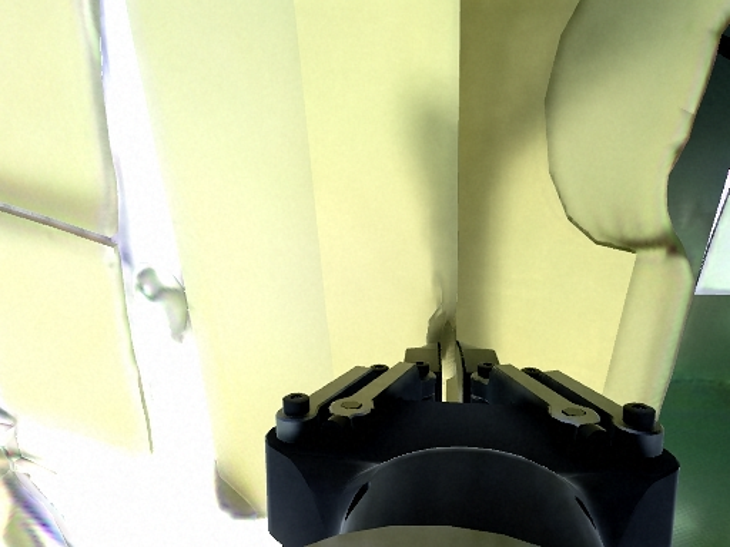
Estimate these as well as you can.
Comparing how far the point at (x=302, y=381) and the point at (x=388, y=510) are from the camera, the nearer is the point at (x=388, y=510).
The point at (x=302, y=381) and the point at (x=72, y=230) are 245 mm apart.
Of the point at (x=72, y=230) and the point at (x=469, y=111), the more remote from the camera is the point at (x=72, y=230).
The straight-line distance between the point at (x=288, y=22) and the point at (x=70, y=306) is 365 mm.
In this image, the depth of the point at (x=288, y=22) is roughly 314 mm.
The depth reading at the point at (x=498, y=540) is 50 mm.
